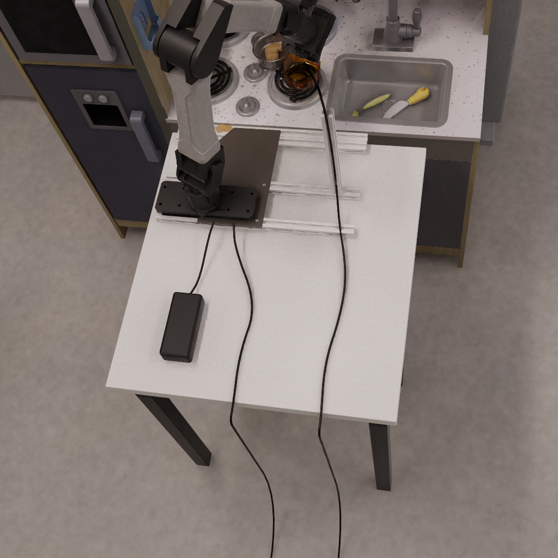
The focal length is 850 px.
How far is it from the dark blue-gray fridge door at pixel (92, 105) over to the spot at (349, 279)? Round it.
about 0.8 m
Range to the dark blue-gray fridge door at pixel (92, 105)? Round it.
about 1.9 m
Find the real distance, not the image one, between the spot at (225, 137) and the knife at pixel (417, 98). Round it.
about 0.5 m
